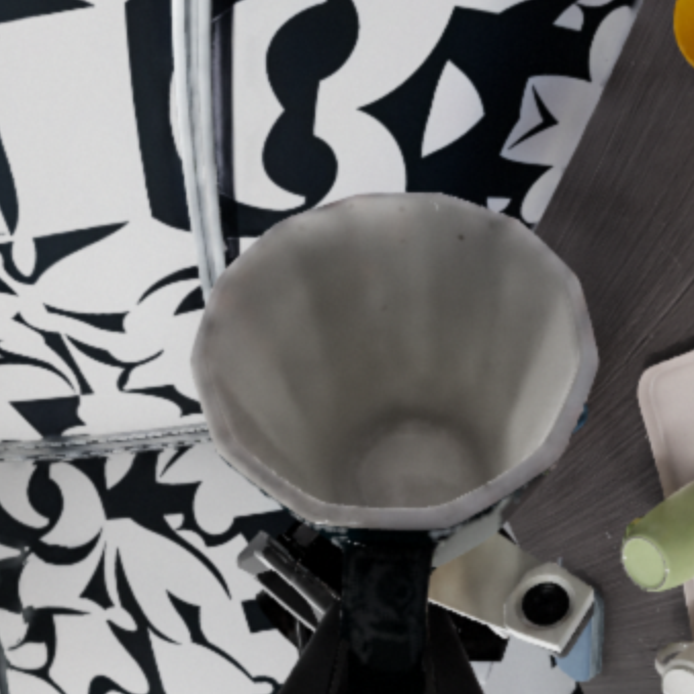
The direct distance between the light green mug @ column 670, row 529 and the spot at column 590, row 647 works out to 35.5 cm.
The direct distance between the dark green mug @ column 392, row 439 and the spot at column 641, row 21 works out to 44.5 cm.
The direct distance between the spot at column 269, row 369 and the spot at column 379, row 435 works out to 7.7 cm.
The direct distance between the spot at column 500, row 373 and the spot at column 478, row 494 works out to 8.0 cm.
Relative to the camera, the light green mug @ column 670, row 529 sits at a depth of 30.9 cm.
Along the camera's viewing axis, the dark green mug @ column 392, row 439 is 19.5 cm out.
